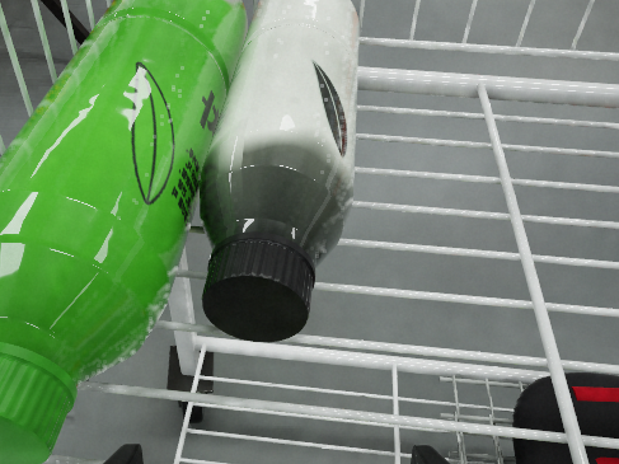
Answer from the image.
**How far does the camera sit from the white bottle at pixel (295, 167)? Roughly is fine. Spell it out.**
Eighteen centimetres

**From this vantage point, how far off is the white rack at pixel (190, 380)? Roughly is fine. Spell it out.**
Fifty-two centimetres

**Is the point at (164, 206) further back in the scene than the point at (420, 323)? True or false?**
False

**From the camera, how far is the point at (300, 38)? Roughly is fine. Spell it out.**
Twenty-three centimetres

